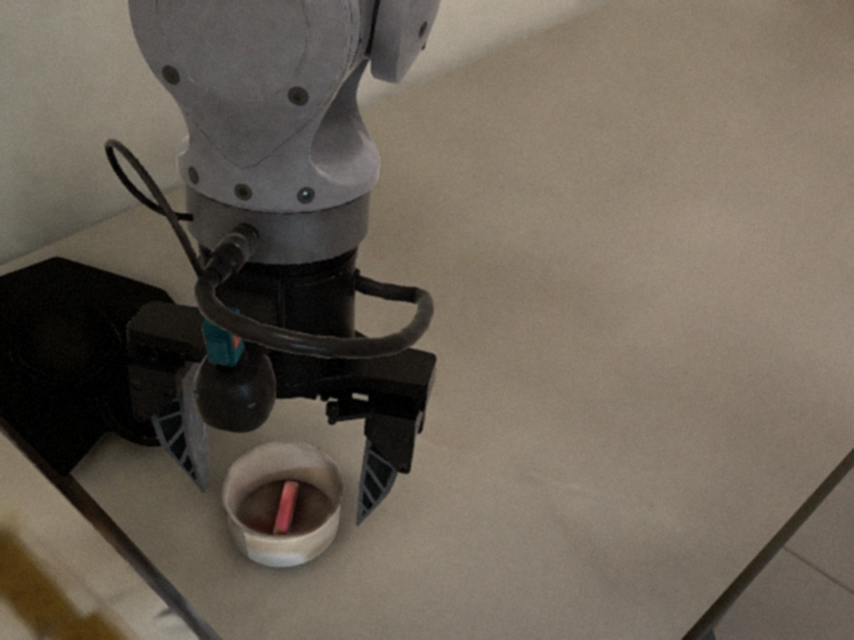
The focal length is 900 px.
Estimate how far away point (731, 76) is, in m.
0.898
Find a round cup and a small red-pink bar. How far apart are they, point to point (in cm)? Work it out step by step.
Round cup: at (246, 496), depth ≈ 49.2 cm
Small red-pink bar: at (288, 508), depth ≈ 47.4 cm
Offset in the image plane ≈ 2.6 cm
Depth offset = 49.2 - 47.4 = 1.8 cm
Total distance = √(offset in the image plane² + depth offset²) = √(2.6² + 1.8²) = 3.2 cm
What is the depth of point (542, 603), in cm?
45.9
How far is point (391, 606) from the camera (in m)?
0.452
